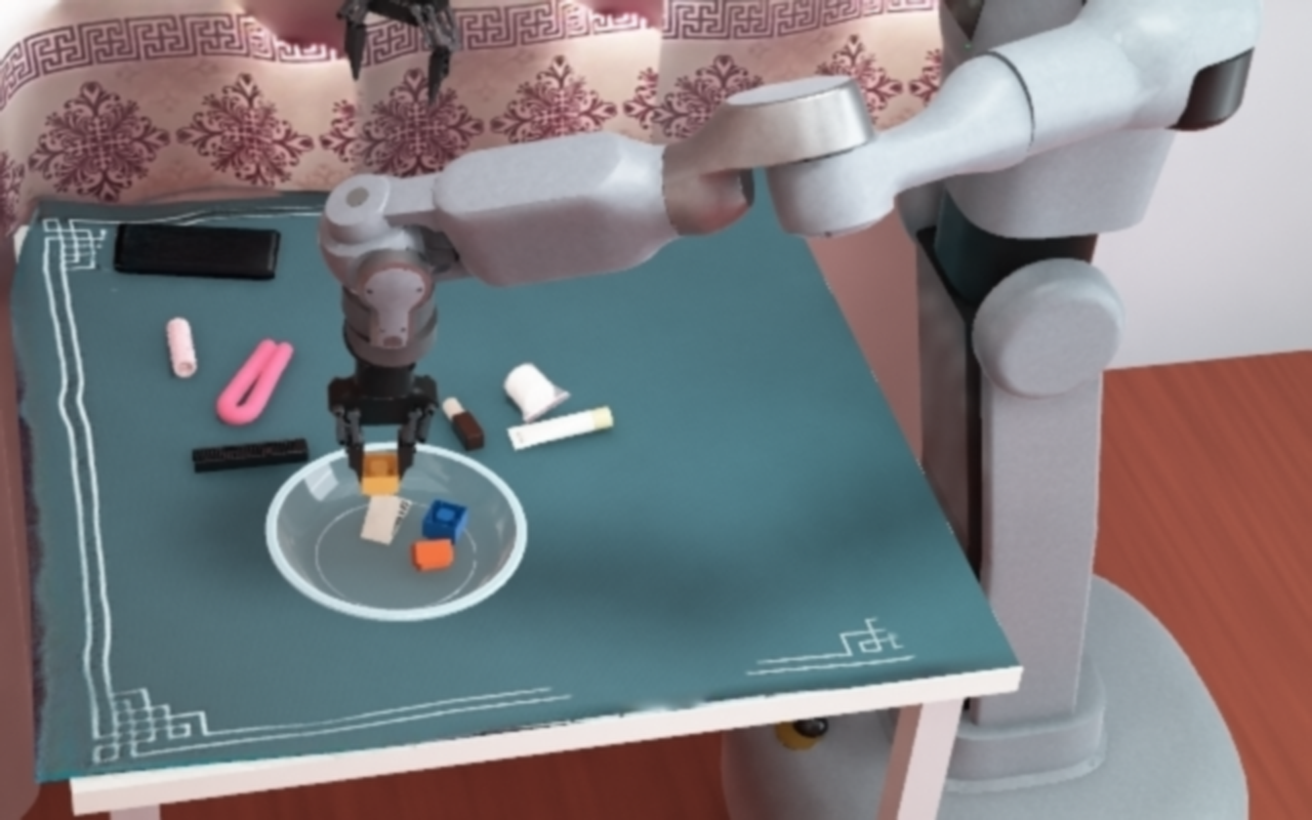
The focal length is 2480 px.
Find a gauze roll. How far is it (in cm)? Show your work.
Pixel: (531, 392)
Edges: (520, 367), (548, 409)
Apparent size = sqrt((548 - 520)^2 + (409 - 367)^2) = 50 px
True size: about 5.1 cm
Depth = focal length * true size / apparent size = 2480 * 5.1 / 50 = 253.0 cm
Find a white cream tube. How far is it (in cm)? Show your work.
Pixel: (558, 427)
Edges: (510, 439), (592, 419)
Apparent size = sqrt((592 - 510)^2 + (439 - 419)^2) = 84 px
True size: about 8.0 cm
Depth = focal length * true size / apparent size = 2480 * 8.0 / 84 = 236.2 cm
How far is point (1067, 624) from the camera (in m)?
2.595
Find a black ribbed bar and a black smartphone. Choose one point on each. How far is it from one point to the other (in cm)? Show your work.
Black ribbed bar: at (230, 454), depth: about 230.7 cm
Black smartphone: at (169, 249), depth: about 253.7 cm
Gap in the image plane: about 23.0 cm
Depth gap = 253.7 - 230.7 = 23.0 cm
Straight-line distance = sqrt(gap in the image plane^2 + depth gap^2) = sqrt(23.0^2 + 23.0^2) = 32.5 cm
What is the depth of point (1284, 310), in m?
3.761
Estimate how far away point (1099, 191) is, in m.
2.236
